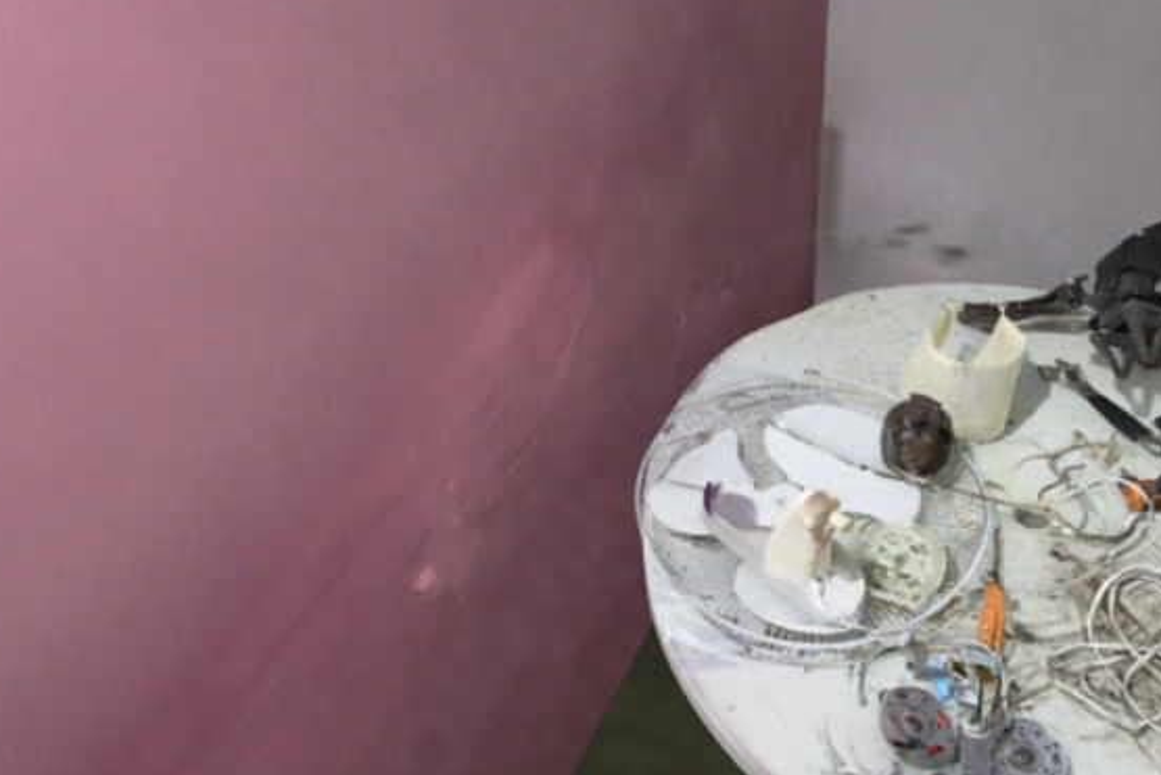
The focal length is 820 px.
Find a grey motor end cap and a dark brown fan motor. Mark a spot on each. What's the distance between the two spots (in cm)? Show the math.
Grey motor end cap: at (901, 719), depth ≈ 95.6 cm
Dark brown fan motor: at (915, 445), depth ≈ 115.9 cm
Offset in the image plane ≈ 32.2 cm
Depth offset = 115.9 − 95.6 = 20.3 cm
Straight-line distance = √(offset in the image plane² + depth offset²) = √(32.2² + 20.3²) = 38.1 cm
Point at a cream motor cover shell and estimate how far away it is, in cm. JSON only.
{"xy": [967, 404], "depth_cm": 122.5}
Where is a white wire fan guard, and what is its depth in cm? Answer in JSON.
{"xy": [863, 640], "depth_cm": 100.2}
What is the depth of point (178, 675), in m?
0.78
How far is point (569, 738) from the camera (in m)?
1.71
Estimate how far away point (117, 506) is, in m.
0.68
